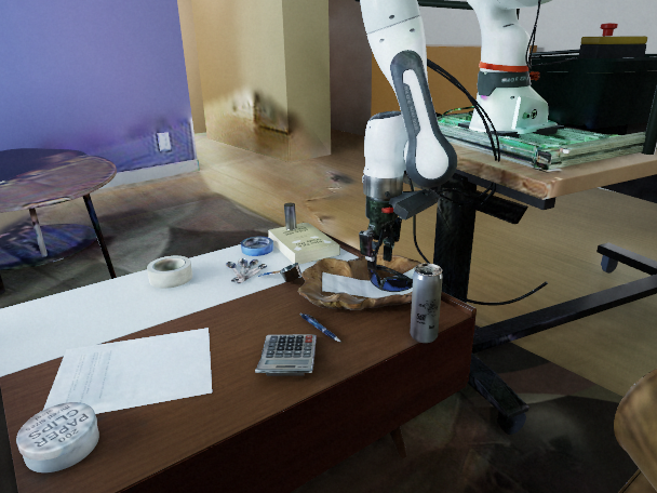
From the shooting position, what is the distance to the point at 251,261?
135.3 cm

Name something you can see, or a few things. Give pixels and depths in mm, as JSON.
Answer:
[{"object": "grey calculator", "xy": [281, 363], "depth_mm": 905}, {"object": "blue tape roll", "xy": [246, 243], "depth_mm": 1453}, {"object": "white board", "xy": [78, 316], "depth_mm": 1120}, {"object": "white round container", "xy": [53, 463], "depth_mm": 711}, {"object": "white paper sheet", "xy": [96, 382], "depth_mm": 901}, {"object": "silver can", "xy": [420, 304], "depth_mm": 957}]

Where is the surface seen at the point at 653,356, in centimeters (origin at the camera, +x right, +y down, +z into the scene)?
(107.0, 36.1, 161.3)

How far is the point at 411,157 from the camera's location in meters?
0.954

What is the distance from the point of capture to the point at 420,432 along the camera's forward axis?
131.1 centimetres

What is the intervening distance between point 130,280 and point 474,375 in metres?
0.947

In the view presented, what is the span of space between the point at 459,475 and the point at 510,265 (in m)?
1.285

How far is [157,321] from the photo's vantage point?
109.1 cm

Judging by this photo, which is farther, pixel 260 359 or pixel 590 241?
pixel 590 241

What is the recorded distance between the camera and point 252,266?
134.2 centimetres

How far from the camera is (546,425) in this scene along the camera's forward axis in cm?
132.6

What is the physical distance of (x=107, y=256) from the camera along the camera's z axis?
70.78 inches

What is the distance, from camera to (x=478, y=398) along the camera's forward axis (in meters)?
1.429

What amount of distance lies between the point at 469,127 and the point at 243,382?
85.1 cm

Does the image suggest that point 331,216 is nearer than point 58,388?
No

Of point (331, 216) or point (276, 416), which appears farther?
point (331, 216)

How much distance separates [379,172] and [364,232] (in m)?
0.138

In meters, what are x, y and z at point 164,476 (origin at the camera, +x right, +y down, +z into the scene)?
(-0.239, 0.336, 0.722)
